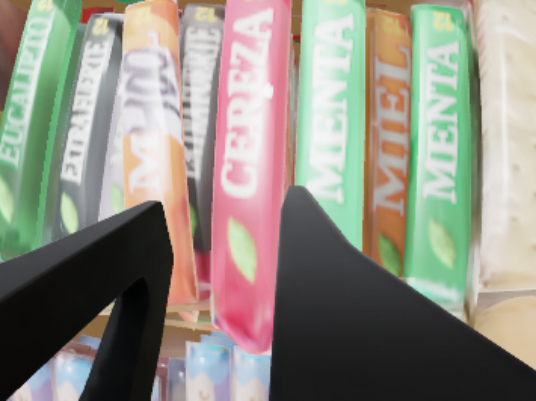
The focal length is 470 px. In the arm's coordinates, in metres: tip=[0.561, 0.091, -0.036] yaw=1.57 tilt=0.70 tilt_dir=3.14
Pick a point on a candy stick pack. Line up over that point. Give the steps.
Candy stick pack: pixel (257, 109)
Going straight down, the gripper lands at: (249, 231)
Gap right in the image ~ 0.001 m
Gap up in the image ~ 0.031 m
Image right, in the arm's axes = (cos(yaw), sin(yaw)) = (cos(1.57), sin(1.57)) = (0.001, 1.000)
Image up, in the arm's axes = (-sin(yaw), cos(yaw)) = (-1.000, 0.001)
Move = gap right * image right + gap up * image up = 0.001 * (0.001, 1.000) + 0.031 * (-1.000, 0.001) = (-0.031, 0.001) m
Goal = tip + move = (0.561, 0.091) + (-0.031, 0.001) = (0.530, 0.092) m
Distance to move = sqrt((-0.031)**2 + 0.001**2) = 0.031 m
Lined up before moving (within 0.02 m)? 0.031 >= 0.02, so no
